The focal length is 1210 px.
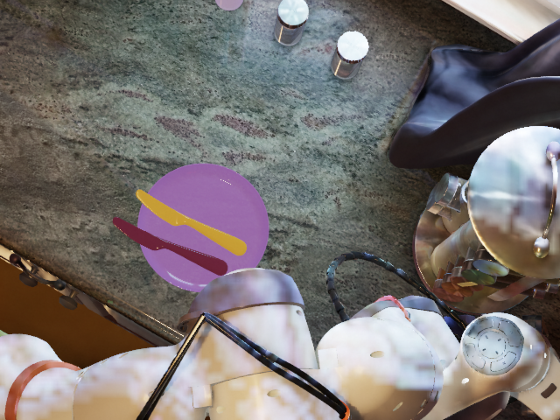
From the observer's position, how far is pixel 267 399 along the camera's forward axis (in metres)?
1.097

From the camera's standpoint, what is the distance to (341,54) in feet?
5.589

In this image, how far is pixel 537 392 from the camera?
4.923 feet

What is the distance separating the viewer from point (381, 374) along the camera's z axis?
1.136m

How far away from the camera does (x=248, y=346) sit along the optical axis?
109.0 cm

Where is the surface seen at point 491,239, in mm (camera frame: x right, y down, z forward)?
(246, 34, 1414)

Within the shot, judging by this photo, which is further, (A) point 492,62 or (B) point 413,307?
(A) point 492,62

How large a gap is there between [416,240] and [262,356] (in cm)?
67.5

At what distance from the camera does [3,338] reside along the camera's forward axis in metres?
1.330

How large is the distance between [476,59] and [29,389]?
855 mm

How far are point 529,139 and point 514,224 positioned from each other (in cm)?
10.6

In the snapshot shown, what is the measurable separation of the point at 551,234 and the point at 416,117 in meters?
0.404

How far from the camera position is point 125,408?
110.3 centimetres

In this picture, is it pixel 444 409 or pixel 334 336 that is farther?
pixel 444 409

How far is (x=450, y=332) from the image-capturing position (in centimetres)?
148.3

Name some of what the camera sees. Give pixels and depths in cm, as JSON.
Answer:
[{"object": "spice jar", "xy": [340, 65], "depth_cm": 173.8}, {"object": "yellow plastic knife", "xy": [237, 247], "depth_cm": 172.0}, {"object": "maroon plastic knife", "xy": [207, 264], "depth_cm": 170.9}]

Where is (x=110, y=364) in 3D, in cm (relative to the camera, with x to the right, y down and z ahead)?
(-16.0, 14.6, 114.7)

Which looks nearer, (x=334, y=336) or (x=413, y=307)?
(x=334, y=336)
